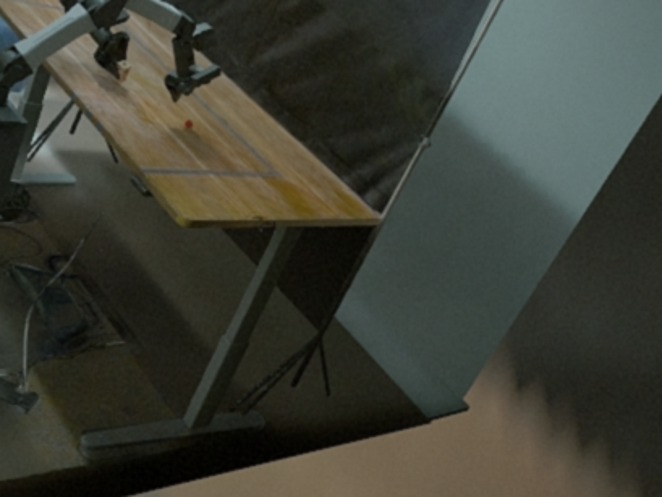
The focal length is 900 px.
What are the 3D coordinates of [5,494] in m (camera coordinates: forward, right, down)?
(2.384, -0.866, 0.655)

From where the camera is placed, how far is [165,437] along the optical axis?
9.142 ft

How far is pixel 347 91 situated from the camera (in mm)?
2861

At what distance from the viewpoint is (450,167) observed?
3.80 metres

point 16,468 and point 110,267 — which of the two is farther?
point 110,267

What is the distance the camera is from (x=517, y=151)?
3.58 meters

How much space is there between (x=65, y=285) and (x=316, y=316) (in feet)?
3.10

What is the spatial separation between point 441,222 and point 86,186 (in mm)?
1549

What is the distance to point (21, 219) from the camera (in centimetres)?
350.0

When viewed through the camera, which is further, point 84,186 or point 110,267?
point 84,186

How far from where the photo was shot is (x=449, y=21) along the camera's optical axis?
2586mm

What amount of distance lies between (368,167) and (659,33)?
47.10 inches

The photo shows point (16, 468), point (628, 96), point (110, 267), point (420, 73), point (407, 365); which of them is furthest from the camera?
point (407, 365)

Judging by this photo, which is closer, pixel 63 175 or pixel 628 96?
pixel 628 96

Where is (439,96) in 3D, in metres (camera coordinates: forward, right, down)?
(2.622, 0.314, -0.441)

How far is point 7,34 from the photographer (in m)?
4.00

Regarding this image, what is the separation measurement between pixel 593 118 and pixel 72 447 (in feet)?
7.06

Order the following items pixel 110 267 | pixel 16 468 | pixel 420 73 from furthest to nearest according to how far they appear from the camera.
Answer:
pixel 110 267, pixel 420 73, pixel 16 468

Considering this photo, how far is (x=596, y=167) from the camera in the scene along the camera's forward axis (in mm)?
3356

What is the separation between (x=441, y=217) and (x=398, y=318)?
0.50 metres

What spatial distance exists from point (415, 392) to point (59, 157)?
1.89 meters

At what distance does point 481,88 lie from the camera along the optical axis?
3684 mm

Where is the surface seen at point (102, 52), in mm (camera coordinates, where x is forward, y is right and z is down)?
(2630, -671, -576)
